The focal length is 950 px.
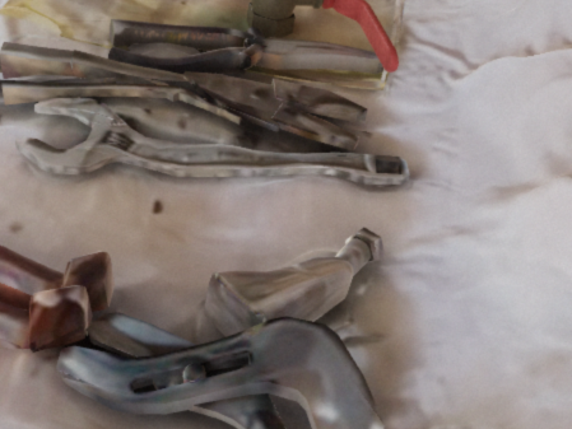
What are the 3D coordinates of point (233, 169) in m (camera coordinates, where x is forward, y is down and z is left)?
(0.454, -0.021, 0.025)

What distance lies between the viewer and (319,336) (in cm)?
34.7

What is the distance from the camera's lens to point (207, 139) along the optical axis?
474mm

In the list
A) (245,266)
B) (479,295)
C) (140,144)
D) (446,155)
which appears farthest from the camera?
(446,155)

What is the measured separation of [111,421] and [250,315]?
6.4cm

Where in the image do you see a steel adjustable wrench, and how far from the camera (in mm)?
(135, 148), 454 mm

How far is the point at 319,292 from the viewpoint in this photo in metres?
0.38

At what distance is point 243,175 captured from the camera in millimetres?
456

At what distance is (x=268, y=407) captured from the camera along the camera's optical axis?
34.0 cm

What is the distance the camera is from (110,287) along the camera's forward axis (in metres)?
0.38

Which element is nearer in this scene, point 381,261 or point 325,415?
point 325,415

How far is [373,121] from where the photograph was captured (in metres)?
0.53

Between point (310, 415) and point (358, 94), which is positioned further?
point (358, 94)

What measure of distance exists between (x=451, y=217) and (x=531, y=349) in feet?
0.32

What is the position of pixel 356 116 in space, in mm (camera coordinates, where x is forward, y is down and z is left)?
(500, -51, -37)

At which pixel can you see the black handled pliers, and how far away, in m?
(311, 54), 0.530 m

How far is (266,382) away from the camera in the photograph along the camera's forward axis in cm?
33.8

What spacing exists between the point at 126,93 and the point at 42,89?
41 mm

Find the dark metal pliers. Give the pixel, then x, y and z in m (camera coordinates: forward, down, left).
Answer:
[260,103], at (0.492, -0.057, 0.013)

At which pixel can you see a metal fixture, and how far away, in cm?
(224, 298), 37.3 cm

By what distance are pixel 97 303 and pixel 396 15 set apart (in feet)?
1.02
